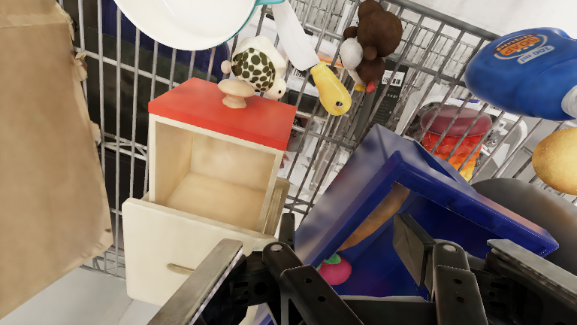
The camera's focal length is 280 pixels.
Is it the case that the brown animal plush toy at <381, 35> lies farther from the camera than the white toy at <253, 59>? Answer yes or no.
no
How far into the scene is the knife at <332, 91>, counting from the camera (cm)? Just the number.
28.1
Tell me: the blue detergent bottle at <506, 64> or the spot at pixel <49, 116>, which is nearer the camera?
blue detergent bottle at <506, 64>
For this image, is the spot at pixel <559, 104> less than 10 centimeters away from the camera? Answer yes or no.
no
